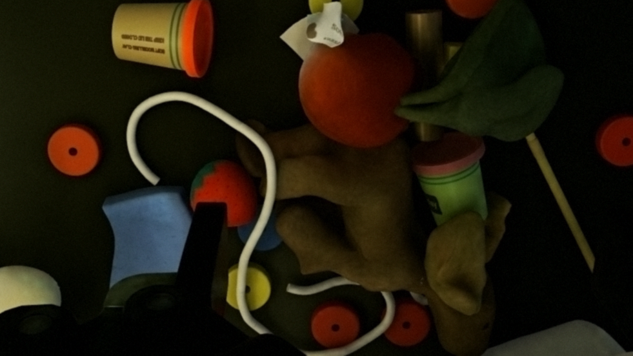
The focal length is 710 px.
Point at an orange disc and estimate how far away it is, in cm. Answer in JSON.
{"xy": [65, 165], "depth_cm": 50.8}
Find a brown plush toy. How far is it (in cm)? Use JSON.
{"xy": [370, 203], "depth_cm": 46.2}
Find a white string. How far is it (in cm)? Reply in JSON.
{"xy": [253, 136], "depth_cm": 47.7}
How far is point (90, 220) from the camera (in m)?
0.531
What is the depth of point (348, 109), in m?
0.436
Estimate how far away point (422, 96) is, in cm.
44.4
